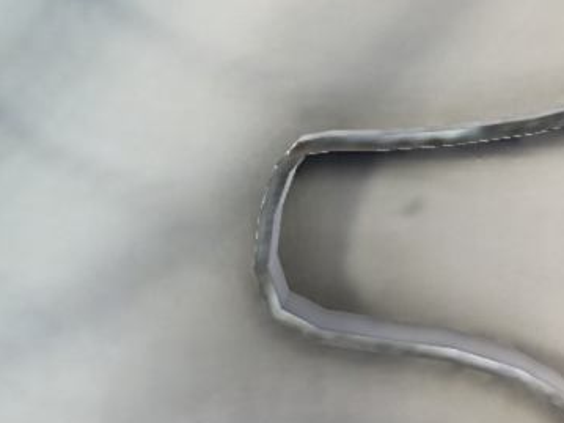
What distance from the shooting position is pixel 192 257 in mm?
182

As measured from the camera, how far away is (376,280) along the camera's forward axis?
18.1cm

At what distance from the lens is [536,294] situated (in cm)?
18.0

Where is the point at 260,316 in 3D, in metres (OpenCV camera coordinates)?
(-0.002, 0.012, 0.182)

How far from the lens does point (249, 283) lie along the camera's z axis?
0.596ft

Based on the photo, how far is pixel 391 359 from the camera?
0.596 ft

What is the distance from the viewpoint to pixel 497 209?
179 millimetres

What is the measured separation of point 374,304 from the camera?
181mm

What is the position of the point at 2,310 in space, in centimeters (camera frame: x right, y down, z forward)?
(-3.2, 1.1, 18.4)

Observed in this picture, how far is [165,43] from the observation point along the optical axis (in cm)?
18.0

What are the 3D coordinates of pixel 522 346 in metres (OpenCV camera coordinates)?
(0.027, 0.015, 0.181)

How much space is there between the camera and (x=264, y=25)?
17.9 cm
